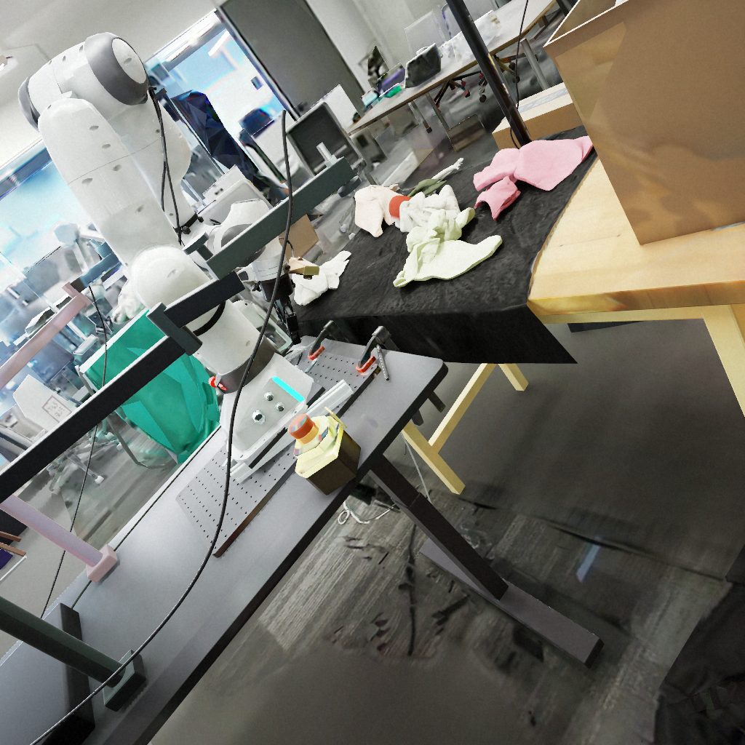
Grasp planning: width of the emergency stop button at x=313, y=447?
10 centimeters

If you stretched a string from the light yellow green cloth at x=428, y=255 straight to the emergency stop button at x=313, y=447, how long would it be?
52 centimeters

Which is farther out, the emergency stop button at x=313, y=447 or the light yellow green cloth at x=428, y=255?
The light yellow green cloth

